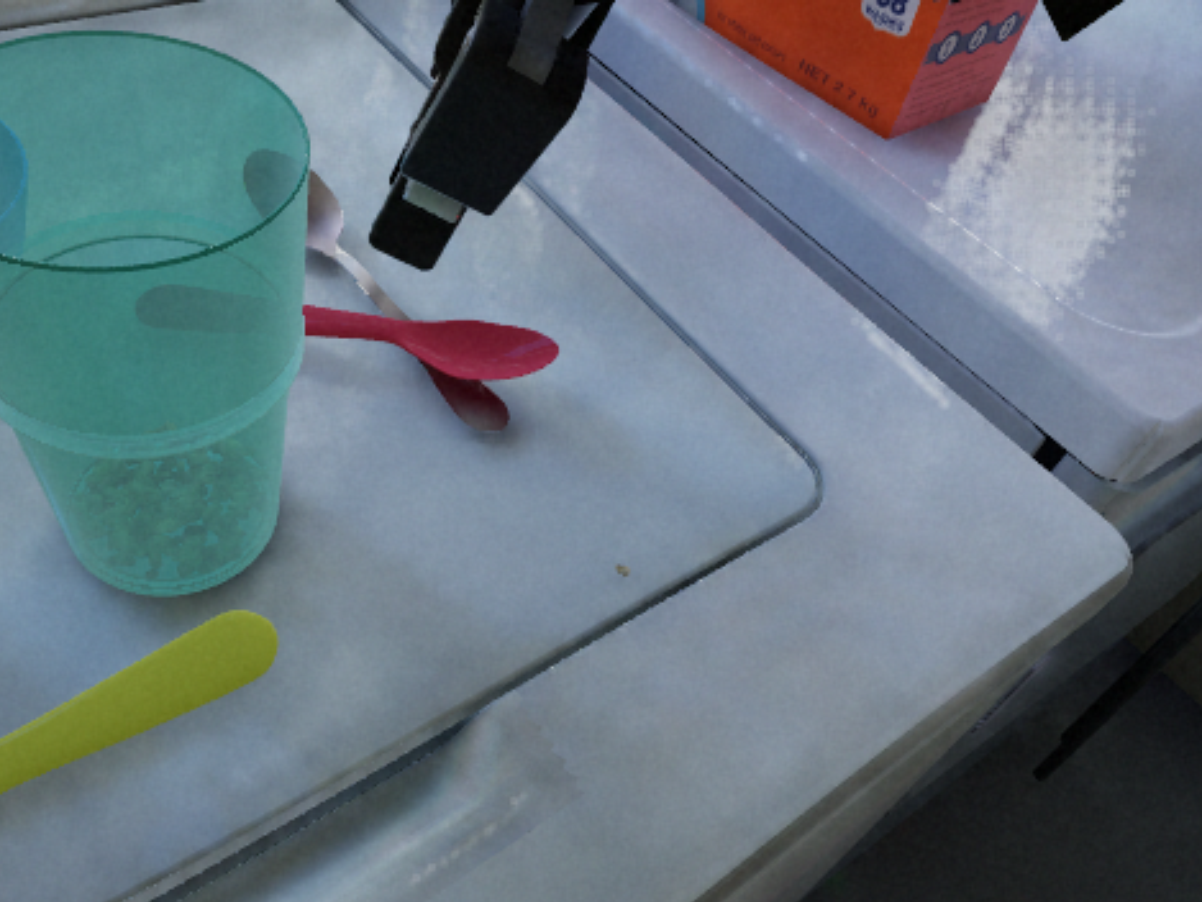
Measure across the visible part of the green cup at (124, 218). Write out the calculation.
True span ≈ 14.9 cm
Opposite edges: (46, 33), (263, 546)
Apparent span = sqrt((263 - 46)^2 + (546 - 33)^2) = 557 px
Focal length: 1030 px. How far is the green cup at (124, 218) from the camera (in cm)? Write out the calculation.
Depth = focal length * true span / apparent span = 1030 * 14.9 / 557 = 27.6 cm
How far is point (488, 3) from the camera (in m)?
0.23
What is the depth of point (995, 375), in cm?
50.0
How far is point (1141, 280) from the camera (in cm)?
52.4
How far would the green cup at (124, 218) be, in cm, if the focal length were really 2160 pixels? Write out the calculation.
Depth = focal length * true span / apparent span = 2160 * 14.9 / 557 = 57.8 cm
